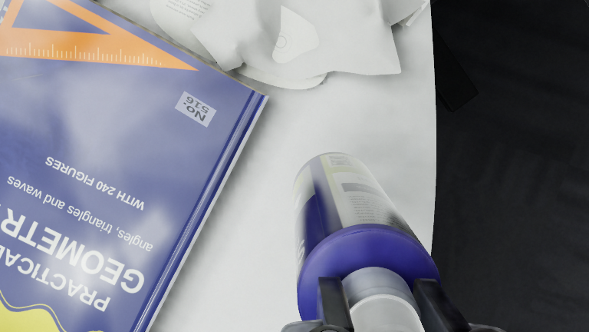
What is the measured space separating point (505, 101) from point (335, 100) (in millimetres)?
849

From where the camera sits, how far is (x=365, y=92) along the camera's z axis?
0.390 m

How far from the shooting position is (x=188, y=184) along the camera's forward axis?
35.3cm

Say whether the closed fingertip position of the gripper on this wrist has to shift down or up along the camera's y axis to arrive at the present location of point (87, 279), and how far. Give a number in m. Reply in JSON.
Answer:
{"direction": "down", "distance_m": 0.035}

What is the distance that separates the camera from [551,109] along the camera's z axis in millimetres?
1117

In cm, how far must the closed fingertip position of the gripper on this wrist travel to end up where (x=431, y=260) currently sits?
2.5

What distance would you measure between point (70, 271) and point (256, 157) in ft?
0.520

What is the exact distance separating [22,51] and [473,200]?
1.009m

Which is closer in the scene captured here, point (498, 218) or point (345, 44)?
point (345, 44)

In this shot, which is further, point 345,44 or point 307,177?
point 345,44

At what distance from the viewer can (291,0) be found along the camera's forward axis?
1.224ft

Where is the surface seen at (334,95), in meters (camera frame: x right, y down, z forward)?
(0.031, -0.055, 0.390)

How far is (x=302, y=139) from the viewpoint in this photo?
1.290 ft

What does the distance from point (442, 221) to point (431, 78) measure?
81.3cm

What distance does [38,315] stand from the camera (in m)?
0.360

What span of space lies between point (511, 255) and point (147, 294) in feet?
3.310

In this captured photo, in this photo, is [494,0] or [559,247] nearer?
[494,0]

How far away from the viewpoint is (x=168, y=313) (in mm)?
409

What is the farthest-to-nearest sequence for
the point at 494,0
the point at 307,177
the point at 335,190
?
the point at 494,0 > the point at 307,177 > the point at 335,190

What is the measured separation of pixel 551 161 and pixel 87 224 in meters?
1.067

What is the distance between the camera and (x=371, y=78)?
388mm

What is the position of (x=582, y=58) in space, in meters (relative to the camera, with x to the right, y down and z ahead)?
(0.637, -0.238, 1.104)

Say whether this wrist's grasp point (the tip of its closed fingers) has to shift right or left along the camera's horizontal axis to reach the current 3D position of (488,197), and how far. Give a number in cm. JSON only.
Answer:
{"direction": "right", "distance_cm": 41.7}

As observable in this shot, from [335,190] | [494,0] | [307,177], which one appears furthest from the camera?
[494,0]

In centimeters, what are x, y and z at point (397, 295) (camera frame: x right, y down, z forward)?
(3.1, 3.9, 15.2)

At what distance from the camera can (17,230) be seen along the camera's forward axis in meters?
0.353

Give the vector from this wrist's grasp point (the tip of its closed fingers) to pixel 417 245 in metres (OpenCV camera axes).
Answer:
(0.015, -0.019, 0.005)
